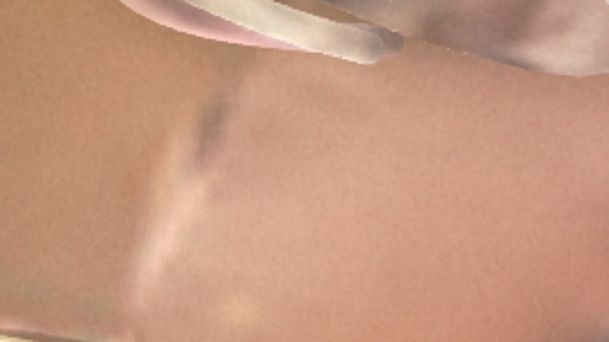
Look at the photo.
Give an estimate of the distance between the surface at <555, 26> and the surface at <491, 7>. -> 7 mm.
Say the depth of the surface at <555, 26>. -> 173 mm.
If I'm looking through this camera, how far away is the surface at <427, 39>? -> 177 mm.
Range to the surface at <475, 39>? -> 176 mm.
